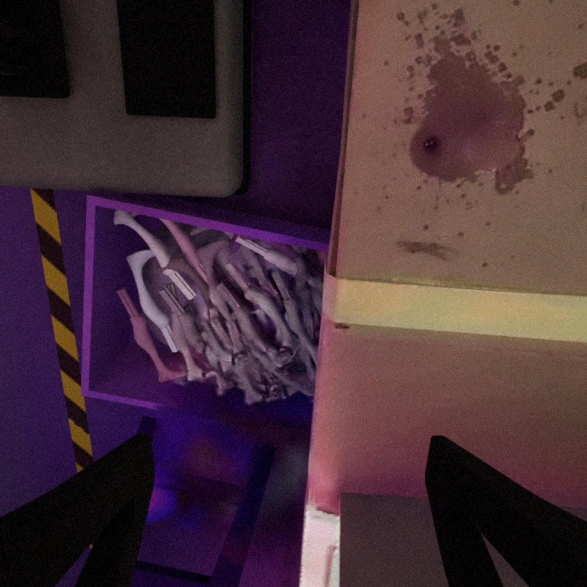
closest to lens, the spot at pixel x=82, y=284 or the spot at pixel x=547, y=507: spot at pixel x=547, y=507
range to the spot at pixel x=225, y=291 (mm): 941
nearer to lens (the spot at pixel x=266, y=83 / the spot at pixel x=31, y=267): spot at pixel x=266, y=83
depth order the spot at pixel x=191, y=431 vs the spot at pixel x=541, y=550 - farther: spot at pixel x=191, y=431
